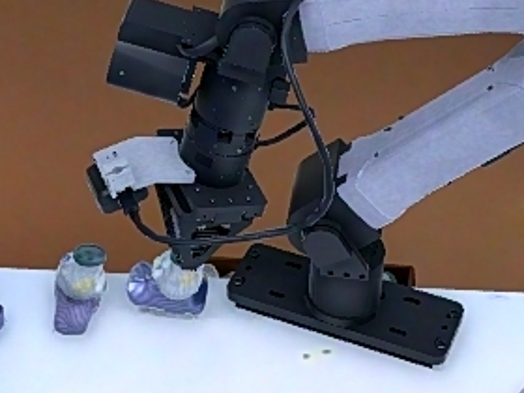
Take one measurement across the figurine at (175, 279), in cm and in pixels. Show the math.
Physical size ≈ 7.0 cm
Endpoints: (130, 271), (209, 285)
Apparent size = √((209 - 130)² + (285 - 271)²) = 80 px
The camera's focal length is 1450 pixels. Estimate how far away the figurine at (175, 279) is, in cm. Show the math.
Distance = focal length × physical size / apparent size = 1450 × 7.0 / 80 = 126.9 cm
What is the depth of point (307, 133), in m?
2.678
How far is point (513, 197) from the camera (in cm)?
253.8
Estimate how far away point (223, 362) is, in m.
1.230
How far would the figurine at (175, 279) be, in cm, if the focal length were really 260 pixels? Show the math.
Distance = focal length × physical size / apparent size = 260 × 7.0 / 80 = 22.8 cm
